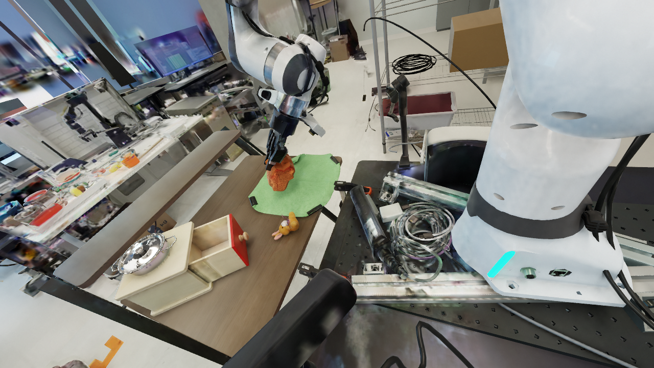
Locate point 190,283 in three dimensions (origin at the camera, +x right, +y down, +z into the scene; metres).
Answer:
(-0.316, 0.229, 0.517)

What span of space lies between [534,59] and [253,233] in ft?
2.146

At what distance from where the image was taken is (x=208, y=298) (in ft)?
1.757

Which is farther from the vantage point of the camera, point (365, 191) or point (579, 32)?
point (365, 191)

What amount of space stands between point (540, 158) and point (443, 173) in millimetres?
336

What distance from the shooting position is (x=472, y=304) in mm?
389

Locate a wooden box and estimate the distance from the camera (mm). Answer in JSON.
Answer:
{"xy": [191, 275], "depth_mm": 504}

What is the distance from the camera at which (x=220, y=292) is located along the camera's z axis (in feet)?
1.772

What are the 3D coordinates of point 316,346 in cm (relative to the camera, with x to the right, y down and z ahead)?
(-0.8, 12.8, 17.6)

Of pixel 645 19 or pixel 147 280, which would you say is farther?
pixel 147 280

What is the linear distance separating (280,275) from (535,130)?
20.61 inches

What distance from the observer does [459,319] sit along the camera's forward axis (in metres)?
0.379

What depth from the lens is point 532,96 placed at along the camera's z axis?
0.152m

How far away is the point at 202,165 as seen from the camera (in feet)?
2.461

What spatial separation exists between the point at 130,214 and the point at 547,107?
87.8 cm

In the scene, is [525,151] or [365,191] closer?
[525,151]

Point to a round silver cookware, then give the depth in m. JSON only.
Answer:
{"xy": [131, 265], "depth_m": 0.481}

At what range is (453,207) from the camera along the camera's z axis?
521 mm

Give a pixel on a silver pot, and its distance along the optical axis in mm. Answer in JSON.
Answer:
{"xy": [160, 257], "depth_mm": 496}

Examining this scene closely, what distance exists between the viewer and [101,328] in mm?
1364
